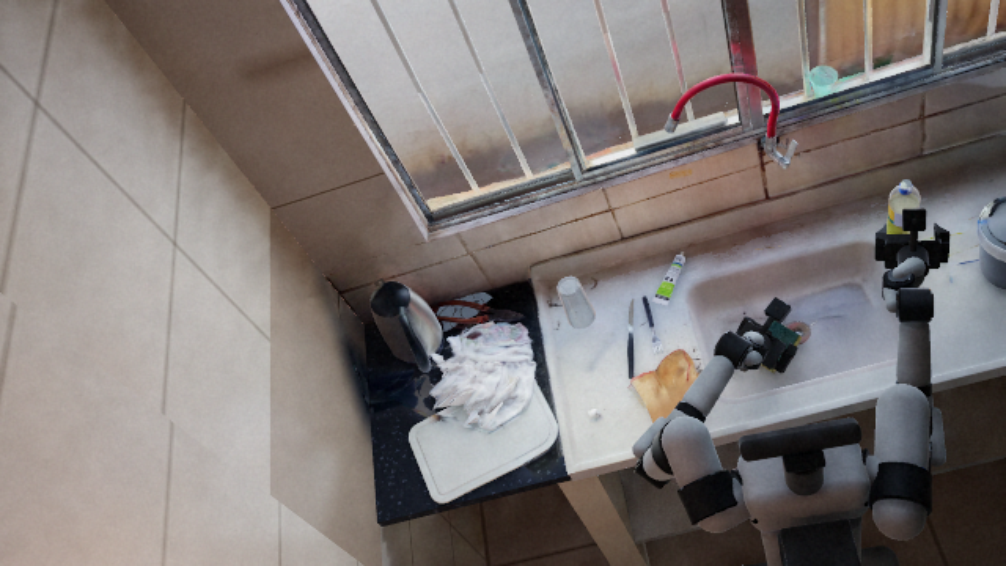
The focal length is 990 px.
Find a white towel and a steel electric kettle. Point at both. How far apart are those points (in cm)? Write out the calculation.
White towel: pixel (483, 359), depth ~ 229.0 cm
Steel electric kettle: pixel (392, 308), depth ~ 219.2 cm
Gap across the image ~ 23.2 cm
Depth gap = 229.0 - 219.2 = 9.8 cm
Distance = sqrt(gap across the image**2 + depth gap**2) = sqrt(23.2**2 + 9.8**2) = 25.2 cm
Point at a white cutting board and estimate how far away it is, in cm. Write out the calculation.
Location: (444, 470)
Opposite edges: (419, 468), (548, 406)
Apparent size = sqrt((548 - 419)**2 + (468 - 406)**2) = 143 px
Physical size ~ 32.0 cm
Depth = focal length * physical size / apparent size = 990 * 32.0 / 143 = 221.5 cm
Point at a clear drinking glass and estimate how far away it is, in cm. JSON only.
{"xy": [576, 312], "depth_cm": 226.4}
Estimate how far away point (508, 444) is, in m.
2.192
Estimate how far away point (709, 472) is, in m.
1.653
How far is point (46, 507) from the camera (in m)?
1.141
